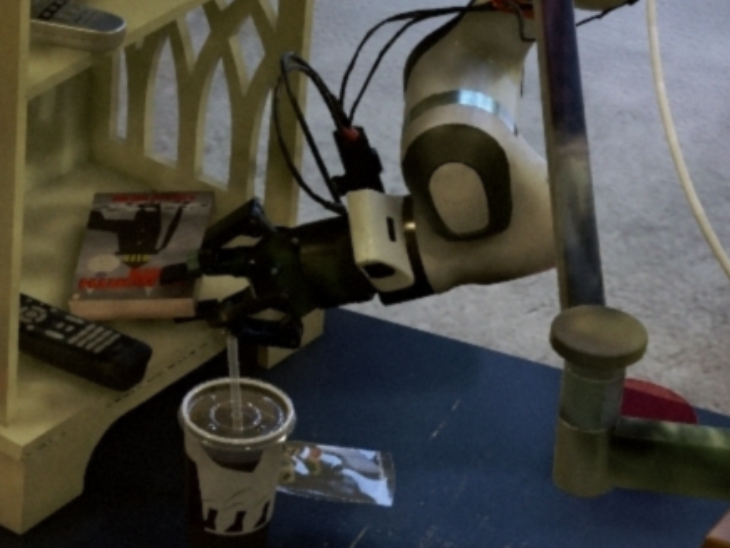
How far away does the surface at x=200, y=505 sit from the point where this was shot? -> About 346 centimeters from the camera.
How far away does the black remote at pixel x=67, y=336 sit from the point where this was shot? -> About 360 centimeters from the camera.
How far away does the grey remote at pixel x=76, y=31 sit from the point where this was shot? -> About 342 centimeters from the camera.
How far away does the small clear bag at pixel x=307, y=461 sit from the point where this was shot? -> About 364 centimeters from the camera.
